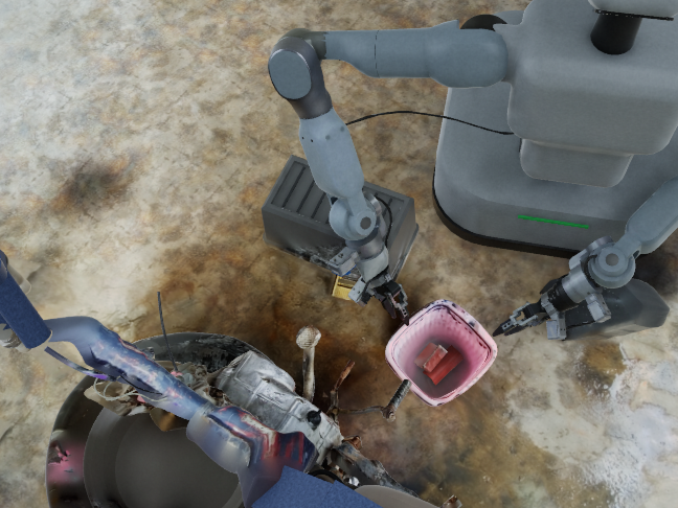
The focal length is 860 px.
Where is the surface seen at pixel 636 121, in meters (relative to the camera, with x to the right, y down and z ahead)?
(0.519, -0.231, 1.481)

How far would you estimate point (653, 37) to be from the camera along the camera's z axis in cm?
143.4

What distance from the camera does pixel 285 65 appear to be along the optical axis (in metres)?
1.561

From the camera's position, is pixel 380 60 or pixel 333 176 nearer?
pixel 380 60

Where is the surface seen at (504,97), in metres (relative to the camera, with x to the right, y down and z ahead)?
(0.397, -0.374, 2.036)

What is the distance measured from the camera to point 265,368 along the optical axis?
5.494 feet

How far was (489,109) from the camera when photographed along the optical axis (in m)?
2.024

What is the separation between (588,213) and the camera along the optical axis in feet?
6.269

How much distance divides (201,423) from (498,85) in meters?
1.083

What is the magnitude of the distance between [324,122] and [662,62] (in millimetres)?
616

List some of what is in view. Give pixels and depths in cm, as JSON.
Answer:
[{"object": "motorcycle assembly", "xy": [229, 436], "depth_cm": 150.9}]

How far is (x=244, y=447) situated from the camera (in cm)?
149.0

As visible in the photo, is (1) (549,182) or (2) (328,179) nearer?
(2) (328,179)

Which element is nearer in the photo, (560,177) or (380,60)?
(380,60)

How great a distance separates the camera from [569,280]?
1807 millimetres

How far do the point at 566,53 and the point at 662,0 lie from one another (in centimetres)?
24.0

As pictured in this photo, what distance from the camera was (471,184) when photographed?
195.7cm

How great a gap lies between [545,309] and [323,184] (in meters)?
0.554
